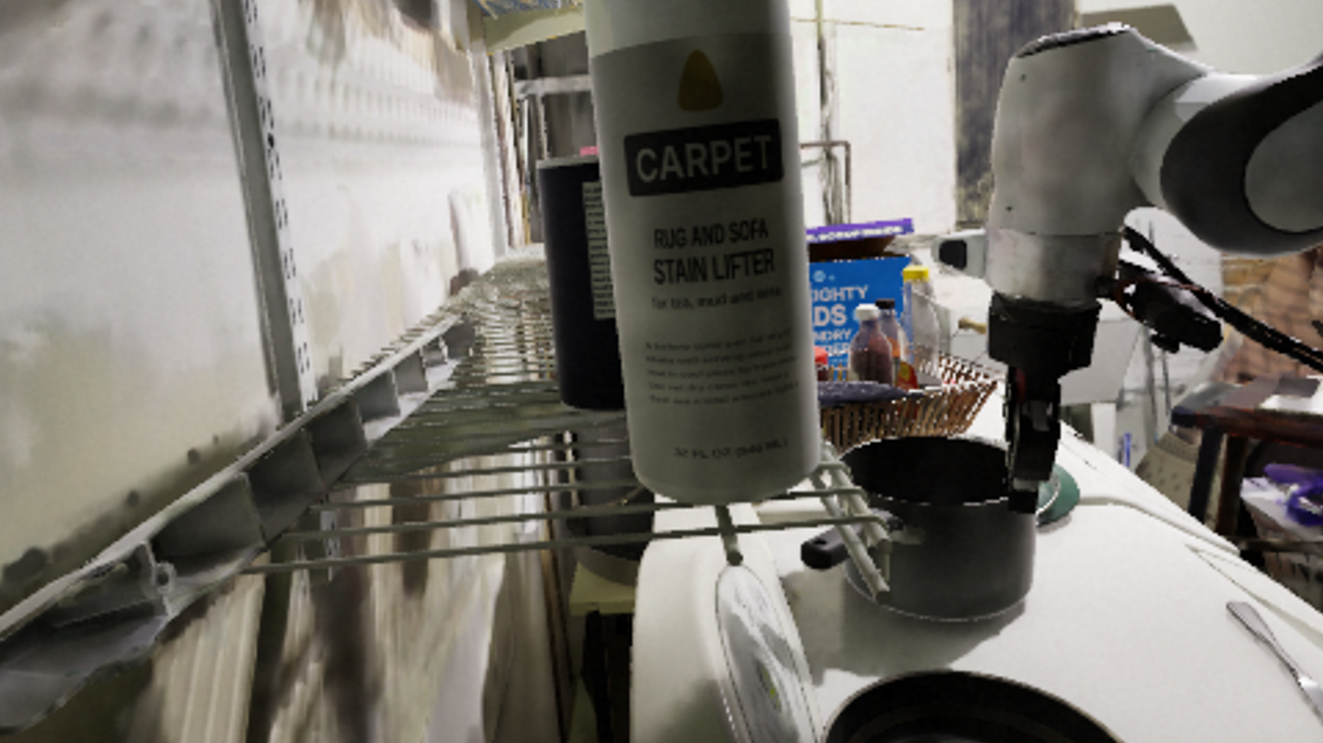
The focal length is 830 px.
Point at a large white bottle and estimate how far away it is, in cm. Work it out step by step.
Pixel: (683, 263)
Edges: (607, 233), (803, 216)
Size in the image = √((803 - 607)² + (233 - 216)²) = 197 px
Actual size ≈ 7.5 cm
Distance = focal length × actual size / size in the image = 830 × 7.5 / 197 = 31.6 cm
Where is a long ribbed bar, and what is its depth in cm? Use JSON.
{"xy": [117, 617], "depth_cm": 26.2}
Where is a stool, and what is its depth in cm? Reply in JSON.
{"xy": [1235, 423], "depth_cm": 180.6}
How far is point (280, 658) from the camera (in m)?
0.508
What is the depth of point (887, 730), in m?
0.616
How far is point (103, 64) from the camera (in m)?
0.382
